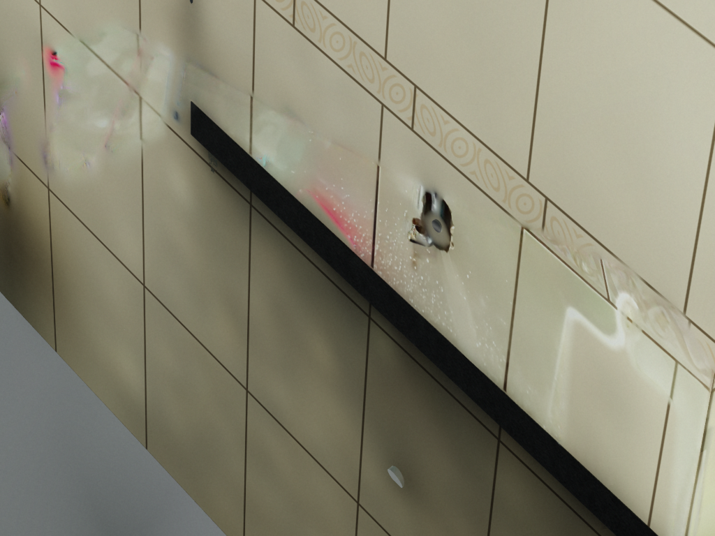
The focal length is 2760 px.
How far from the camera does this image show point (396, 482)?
4.660 meters

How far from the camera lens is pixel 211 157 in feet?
15.608

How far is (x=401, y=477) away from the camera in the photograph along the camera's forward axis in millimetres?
4636

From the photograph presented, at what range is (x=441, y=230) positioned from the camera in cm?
420.8

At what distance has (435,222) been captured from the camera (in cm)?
420.9

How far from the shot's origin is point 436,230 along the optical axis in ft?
13.842

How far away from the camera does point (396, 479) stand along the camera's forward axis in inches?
183.13
